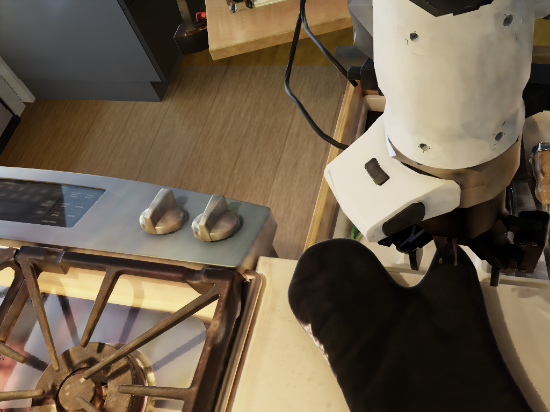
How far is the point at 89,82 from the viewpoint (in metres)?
2.230

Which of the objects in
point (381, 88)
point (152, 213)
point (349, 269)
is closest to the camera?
point (381, 88)

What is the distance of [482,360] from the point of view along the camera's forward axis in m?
0.542

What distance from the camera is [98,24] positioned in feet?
6.405

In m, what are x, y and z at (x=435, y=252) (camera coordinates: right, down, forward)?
(0.156, 0.045, 0.617)

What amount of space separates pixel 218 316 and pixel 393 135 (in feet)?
0.988

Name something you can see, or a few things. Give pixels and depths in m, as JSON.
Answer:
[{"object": "range knob", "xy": [216, 211], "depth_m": 0.703}]

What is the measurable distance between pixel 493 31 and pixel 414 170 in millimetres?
163

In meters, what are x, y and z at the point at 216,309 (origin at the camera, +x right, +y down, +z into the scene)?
(-0.058, 0.103, 0.630)

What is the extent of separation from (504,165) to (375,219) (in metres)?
0.087

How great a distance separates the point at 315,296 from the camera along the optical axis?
612 millimetres

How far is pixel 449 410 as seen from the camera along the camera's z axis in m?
0.526

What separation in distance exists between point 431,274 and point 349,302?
3.21 inches

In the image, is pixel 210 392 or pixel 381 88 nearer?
pixel 381 88

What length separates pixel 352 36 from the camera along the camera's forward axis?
7.109ft

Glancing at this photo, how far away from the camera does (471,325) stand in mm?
561

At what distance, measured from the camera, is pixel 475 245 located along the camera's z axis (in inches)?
19.92
